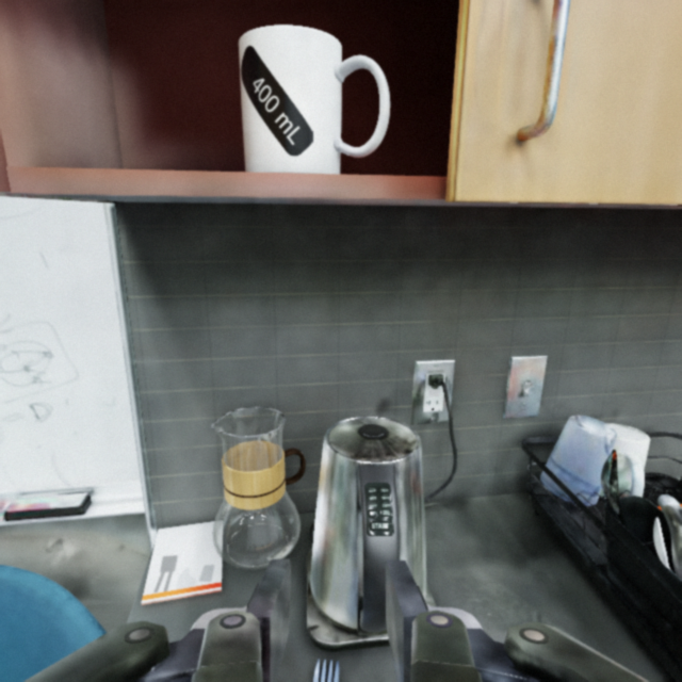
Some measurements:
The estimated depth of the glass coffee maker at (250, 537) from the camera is 612 millimetres.
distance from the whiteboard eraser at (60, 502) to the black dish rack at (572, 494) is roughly 853 millimetres
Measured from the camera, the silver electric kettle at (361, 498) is 450 millimetres away.
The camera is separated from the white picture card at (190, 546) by 674 millimetres.
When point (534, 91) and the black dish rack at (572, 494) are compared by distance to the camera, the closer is point (534, 91).
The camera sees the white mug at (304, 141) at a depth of 354 millimetres.
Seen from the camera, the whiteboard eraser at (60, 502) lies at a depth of 795 millimetres.
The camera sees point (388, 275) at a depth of 664 millimetres.
